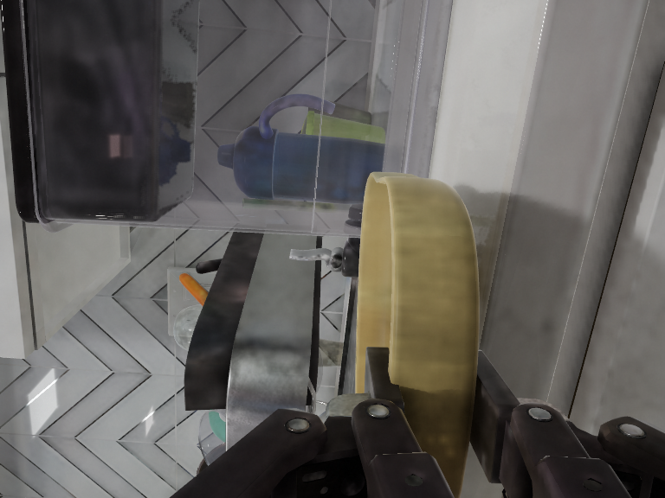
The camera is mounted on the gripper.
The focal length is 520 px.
Q1. farther from camera: the surface at x=224, y=386 than the surface at x=623, y=396? Return JSON.
A1. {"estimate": true}

Q2. I want the one farther from the camera, the surface at x=595, y=410 or the orange handled utensil at x=187, y=284. Return JSON.
A2. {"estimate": "orange handled utensil at x=187, y=284"}

Q3. What's the camera depth reading for the surface at x=402, y=321 (m)? Return JSON.
A3. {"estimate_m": 0.137}

